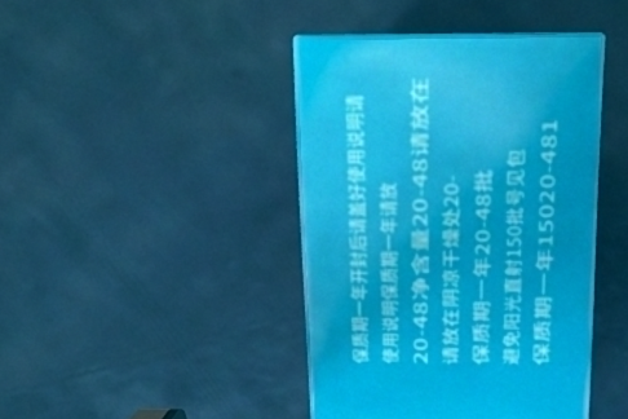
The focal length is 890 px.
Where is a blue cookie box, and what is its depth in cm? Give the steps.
Location: (423, 326)
Edges: (306, 341), (591, 339)
Apparent size = sqrt((591 - 306)^2 + (341 - 339)^2) = 285 px
True size ≈ 5.1 cm
Depth = focal length * true size / apparent size = 890 * 5.1 / 285 = 15.9 cm
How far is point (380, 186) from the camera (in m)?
0.152
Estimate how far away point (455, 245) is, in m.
0.155
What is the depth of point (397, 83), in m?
0.148
